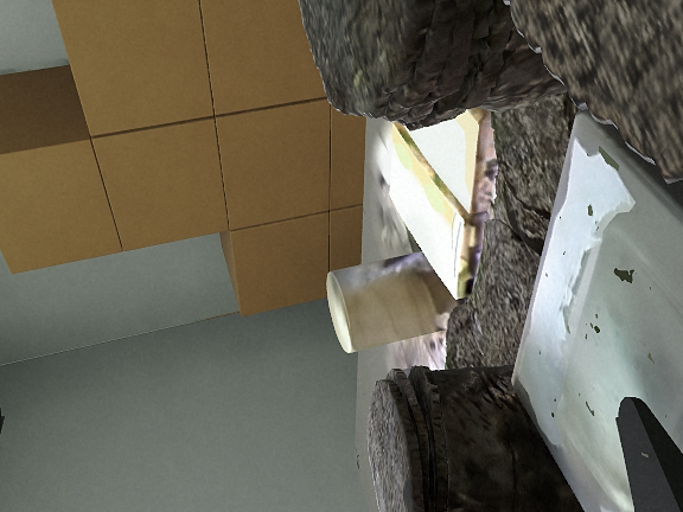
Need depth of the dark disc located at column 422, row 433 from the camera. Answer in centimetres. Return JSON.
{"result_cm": 71.0}
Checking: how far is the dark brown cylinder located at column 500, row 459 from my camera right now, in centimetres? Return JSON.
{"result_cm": 70.4}
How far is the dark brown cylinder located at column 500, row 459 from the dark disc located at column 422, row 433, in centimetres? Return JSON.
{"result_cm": 7.6}
